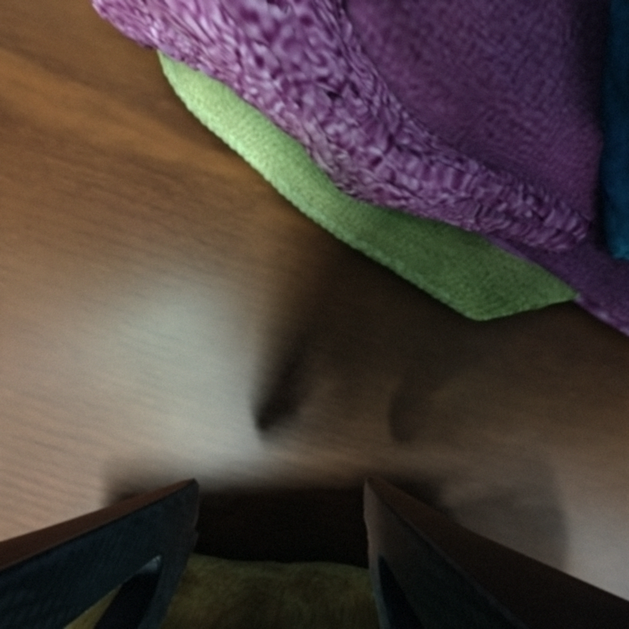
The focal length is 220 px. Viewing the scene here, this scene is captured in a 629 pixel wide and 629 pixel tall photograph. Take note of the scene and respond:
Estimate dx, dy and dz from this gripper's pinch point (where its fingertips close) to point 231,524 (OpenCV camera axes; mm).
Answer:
(-23, 30, 26)

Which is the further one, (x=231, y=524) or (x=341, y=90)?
(x=231, y=524)

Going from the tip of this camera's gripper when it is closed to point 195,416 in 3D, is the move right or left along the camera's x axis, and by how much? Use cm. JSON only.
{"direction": "left", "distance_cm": 3.4}

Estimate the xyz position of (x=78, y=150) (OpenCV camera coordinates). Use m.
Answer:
(-0.074, -0.051, 0.070)

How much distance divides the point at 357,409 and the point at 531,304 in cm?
6.1

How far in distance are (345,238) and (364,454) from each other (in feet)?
0.248

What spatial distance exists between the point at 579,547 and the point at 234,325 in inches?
6.06

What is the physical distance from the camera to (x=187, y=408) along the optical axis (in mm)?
79

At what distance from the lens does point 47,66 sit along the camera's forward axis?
0.067 metres

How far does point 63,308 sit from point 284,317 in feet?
0.246

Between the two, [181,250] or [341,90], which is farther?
[181,250]

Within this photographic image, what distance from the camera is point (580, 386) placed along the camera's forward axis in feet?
0.256

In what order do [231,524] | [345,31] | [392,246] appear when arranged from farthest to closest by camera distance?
[231,524]
[392,246]
[345,31]

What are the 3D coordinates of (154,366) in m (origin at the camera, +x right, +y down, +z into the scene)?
(-0.056, 0.018, 0.078)

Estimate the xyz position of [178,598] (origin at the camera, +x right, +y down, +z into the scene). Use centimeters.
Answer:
(-3.7, 7.7, 6.1)

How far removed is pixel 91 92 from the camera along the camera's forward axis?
6.8 cm

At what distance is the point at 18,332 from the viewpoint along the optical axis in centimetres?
7.7

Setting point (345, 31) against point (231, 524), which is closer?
point (345, 31)

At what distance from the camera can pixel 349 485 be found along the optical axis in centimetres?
8.3

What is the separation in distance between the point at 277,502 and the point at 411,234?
0.104m

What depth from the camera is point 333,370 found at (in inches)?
3.06

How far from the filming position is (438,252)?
63 mm

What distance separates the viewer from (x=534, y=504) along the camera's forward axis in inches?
3.27

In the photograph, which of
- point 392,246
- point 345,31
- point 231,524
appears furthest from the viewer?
point 231,524

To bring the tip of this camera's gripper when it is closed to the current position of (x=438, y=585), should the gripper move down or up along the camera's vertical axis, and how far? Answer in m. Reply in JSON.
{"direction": "up", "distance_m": 0.020}

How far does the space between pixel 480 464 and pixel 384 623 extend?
0.062 metres

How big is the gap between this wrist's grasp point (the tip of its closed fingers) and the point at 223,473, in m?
0.036
